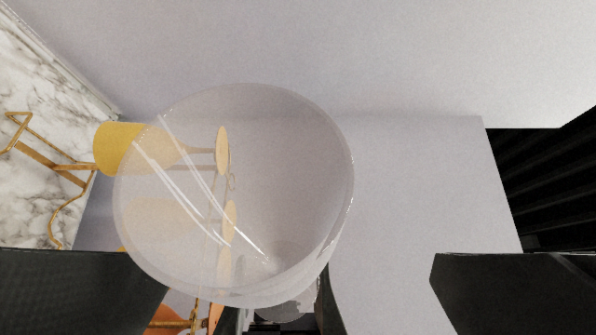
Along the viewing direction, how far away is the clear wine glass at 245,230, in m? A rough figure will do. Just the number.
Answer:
0.14
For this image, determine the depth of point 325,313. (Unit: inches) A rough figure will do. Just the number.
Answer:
9
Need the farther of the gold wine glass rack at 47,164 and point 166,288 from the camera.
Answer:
gold wine glass rack at 47,164
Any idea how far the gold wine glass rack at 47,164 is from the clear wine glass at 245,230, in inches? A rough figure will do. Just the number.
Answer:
19
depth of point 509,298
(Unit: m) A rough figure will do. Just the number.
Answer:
0.05
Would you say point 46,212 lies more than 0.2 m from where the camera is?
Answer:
yes
